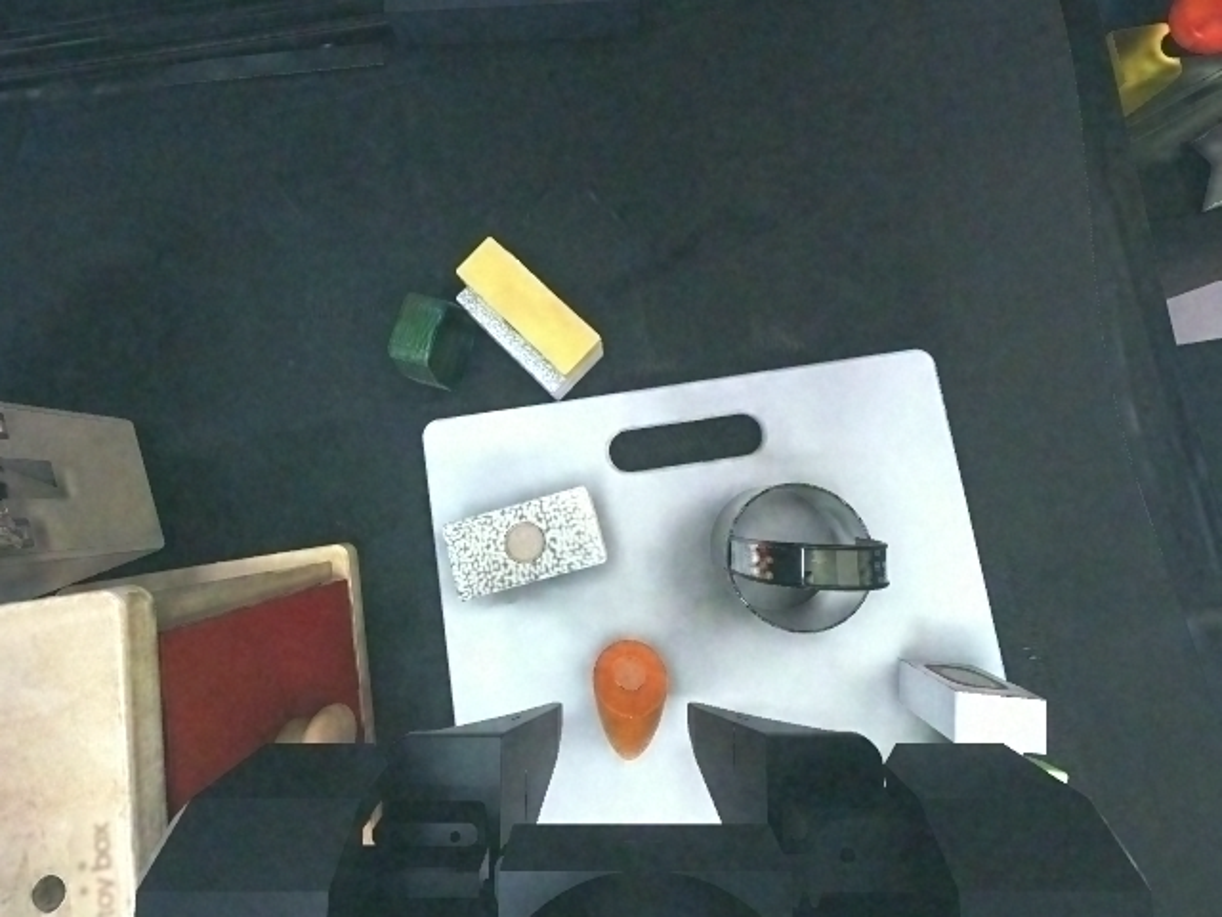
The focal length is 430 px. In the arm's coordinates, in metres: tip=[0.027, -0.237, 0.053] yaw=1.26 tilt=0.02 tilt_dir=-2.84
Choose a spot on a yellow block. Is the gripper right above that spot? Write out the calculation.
Yellow block: pixel (506, 283)
Where the gripper would land: (624, 695)
Gap right in the image ≈ -0.055 m
Gap up in the image ≈ 0.189 m
Image right, in the arm's axes = (cos(yaw), sin(yaw)) = (cos(1.26), sin(1.26)) = (0.306, 0.952)
Image up, in the arm's axes = (-sin(yaw), cos(yaw)) = (-0.952, 0.306)
Move = gap right * image right + gap up * image up = -0.055 * (0.306, 0.952) + 0.189 * (-0.952, 0.306) = (-0.197, 0.005) m
New position = tip + move = (0.027, -0.237) + (-0.197, 0.005) = (-0.170, -0.232) m
Length of the move = sqrt((-0.197)^2 + 0.005^2) = 0.197 m
Lined up (within 0.02 m)? 0.197 >= 0.02, so no
